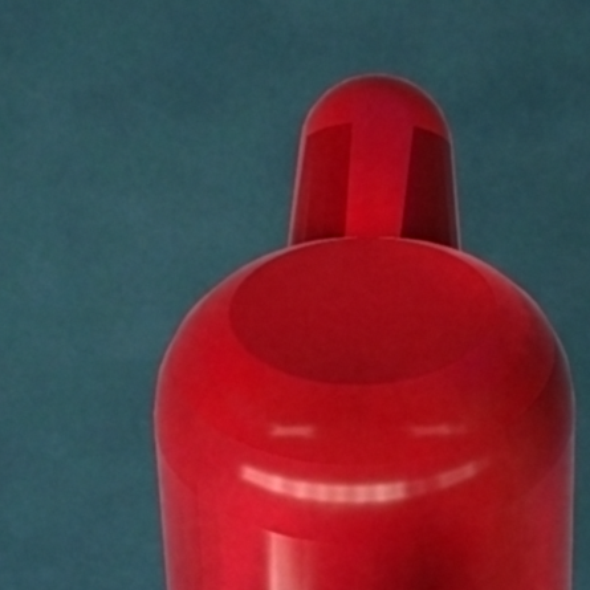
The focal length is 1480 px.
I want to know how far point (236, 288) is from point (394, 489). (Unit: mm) 19
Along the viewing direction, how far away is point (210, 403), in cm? 8.9
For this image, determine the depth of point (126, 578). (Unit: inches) 9.6
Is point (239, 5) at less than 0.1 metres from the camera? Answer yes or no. No
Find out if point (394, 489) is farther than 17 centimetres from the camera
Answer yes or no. No
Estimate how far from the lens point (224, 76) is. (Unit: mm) 199
